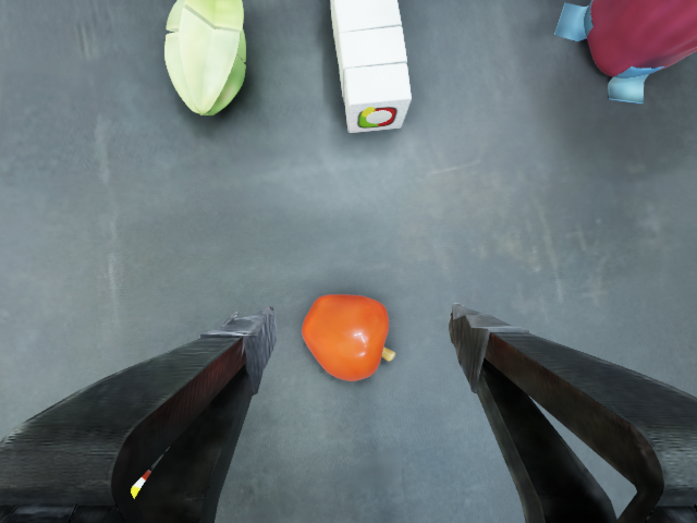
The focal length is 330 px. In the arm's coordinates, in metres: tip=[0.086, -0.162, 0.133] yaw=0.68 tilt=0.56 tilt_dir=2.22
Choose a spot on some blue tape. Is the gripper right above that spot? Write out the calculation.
Blue tape: at (628, 87)
Where the gripper would land: (354, 302)
Gap right in the image ≈ 0.193 m
Gap up in the image ≈ 0.148 m
Image right, in the arm's axes = (cos(yaw), sin(yaw)) = (cos(0.68), sin(0.68)) = (0.778, 0.629)
Image up, in the arm's axes = (-sin(yaw), cos(yaw)) = (-0.629, 0.778)
Move = gap right * image right + gap up * image up = 0.193 * (0.778, 0.629) + 0.148 * (-0.629, 0.778) = (0.057, 0.237) m
Target = tip + move = (0.086, -0.162) + (0.057, 0.237) = (0.143, 0.075) m
Distance to move = sqrt(0.057^2 + 0.237^2) = 0.244 m
Lined up (within 0.02 m)? 0.244 >= 0.02, so no
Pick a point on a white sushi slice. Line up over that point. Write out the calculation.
White sushi slice: at (387, 106)
Where the gripper would land: (354, 302)
Gap right in the image ≈ 0.019 m
Gap up in the image ≈ 0.116 m
Image right, in the arm's axes = (cos(yaw), sin(yaw)) = (cos(0.68), sin(0.68)) = (0.778, 0.629)
Image up, in the arm's axes = (-sin(yaw), cos(yaw)) = (-0.629, 0.778)
Move = gap right * image right + gap up * image up = 0.019 * (0.778, 0.629) + 0.116 * (-0.629, 0.778) = (-0.058, 0.102) m
Target = tip + move = (0.086, -0.162) + (-0.058, 0.102) = (0.028, -0.060) m
Distance to move = sqrt((-0.058)^2 + 0.102^2) = 0.117 m
Already lined up (within 0.02 m)? 0.117 >= 0.02, so no
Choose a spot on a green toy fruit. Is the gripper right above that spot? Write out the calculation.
Green toy fruit: at (202, 47)
Where the gripper would land: (354, 302)
Gap right in the image ≈ -0.089 m
Gap up in the image ≈ 0.149 m
Image right, in the arm's axes = (cos(yaw), sin(yaw)) = (cos(0.68), sin(0.68)) = (0.778, 0.629)
Image up, in the arm's axes = (-sin(yaw), cos(yaw)) = (-0.629, 0.778)
Move = gap right * image right + gap up * image up = -0.089 * (0.778, 0.629) + 0.149 * (-0.629, 0.778) = (-0.163, 0.060) m
Target = tip + move = (0.086, -0.162) + (-0.163, 0.060) = (-0.077, -0.102) m
Distance to move = sqrt((-0.163)^2 + 0.060^2) = 0.174 m
Lined up (within 0.02 m)? 0.174 >= 0.02, so no
